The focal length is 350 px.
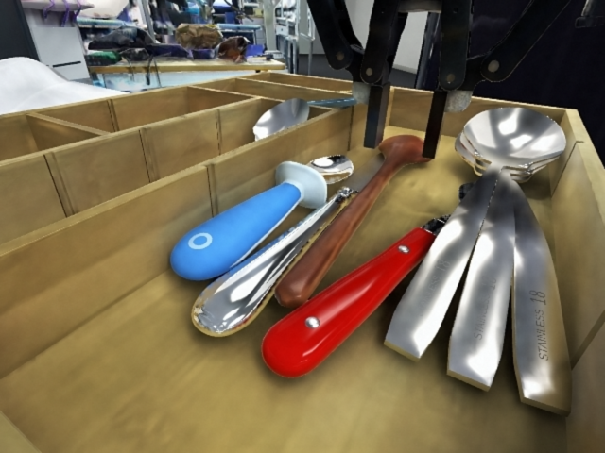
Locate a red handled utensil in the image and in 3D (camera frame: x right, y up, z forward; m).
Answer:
(367,289), at (0.022, -0.021, 0.120)

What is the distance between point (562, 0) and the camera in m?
0.146

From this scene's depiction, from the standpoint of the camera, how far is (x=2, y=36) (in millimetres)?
817

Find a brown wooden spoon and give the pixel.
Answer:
(338, 236)

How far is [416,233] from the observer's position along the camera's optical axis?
0.483 feet

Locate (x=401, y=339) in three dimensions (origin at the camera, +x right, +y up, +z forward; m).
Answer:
(0.031, -0.036, 0.110)

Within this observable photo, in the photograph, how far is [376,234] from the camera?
172mm

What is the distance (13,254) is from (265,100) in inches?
8.23

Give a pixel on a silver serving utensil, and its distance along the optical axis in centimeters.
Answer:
(541, 372), 10.1 centimeters

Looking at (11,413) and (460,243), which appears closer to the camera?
(11,413)

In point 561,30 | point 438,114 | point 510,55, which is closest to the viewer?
point 510,55

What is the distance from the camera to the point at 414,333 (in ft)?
0.364

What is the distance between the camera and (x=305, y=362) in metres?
0.098

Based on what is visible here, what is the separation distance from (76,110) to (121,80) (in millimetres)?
1606

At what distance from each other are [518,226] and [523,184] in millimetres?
107

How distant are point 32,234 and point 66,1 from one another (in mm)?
1693

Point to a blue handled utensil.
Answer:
[223, 253]

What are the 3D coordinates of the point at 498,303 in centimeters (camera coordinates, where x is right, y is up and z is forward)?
(6.5, -2.6, 11.6)

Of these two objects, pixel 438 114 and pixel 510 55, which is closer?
pixel 510 55

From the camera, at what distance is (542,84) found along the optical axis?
4.404ft

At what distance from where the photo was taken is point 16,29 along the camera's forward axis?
89.0cm
